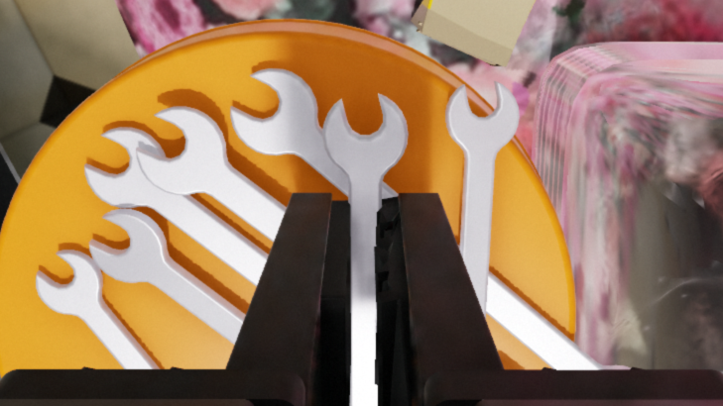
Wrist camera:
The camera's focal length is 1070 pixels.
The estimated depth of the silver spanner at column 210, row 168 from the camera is 19.2 cm.
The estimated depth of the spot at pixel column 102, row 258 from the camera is 19.8 cm.
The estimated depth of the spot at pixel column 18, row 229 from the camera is 20.0 cm.
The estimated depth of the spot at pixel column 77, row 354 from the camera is 20.6 cm.
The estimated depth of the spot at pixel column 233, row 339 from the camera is 20.1 cm.
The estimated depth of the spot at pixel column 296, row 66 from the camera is 19.2 cm.
